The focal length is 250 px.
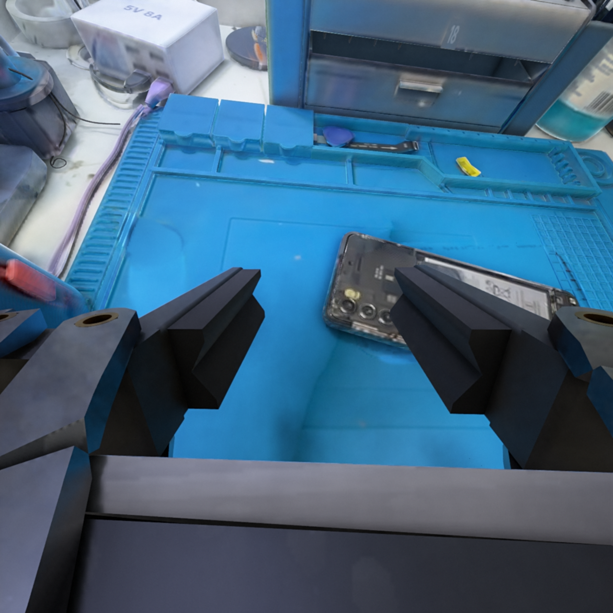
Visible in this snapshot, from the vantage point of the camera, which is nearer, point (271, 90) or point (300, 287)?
point (300, 287)

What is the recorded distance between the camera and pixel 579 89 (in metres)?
0.23

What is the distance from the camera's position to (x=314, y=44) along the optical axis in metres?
0.23

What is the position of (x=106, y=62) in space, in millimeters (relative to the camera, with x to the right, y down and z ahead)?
(-183, -222, 224)

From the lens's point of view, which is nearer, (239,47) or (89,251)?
(89,251)

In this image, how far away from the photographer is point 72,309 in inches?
4.93

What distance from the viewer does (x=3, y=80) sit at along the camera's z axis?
158mm

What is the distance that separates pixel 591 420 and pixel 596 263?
0.823 ft

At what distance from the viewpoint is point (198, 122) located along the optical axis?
20.2 cm

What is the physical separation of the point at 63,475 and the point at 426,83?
299 mm

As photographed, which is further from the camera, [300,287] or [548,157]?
[548,157]

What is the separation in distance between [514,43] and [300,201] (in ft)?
0.65

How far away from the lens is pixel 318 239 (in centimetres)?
18.1

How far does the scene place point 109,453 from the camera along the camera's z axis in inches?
1.86

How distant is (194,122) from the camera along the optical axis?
0.20 metres

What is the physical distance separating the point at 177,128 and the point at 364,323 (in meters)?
0.21

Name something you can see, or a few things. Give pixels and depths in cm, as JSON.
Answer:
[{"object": "white usb charger", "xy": [171, 57], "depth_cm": 20.4}, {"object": "purple-blue pry pick", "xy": [332, 138], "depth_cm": 22.2}]

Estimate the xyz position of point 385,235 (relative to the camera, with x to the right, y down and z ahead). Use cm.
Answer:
(6.1, -5.5, 18.9)
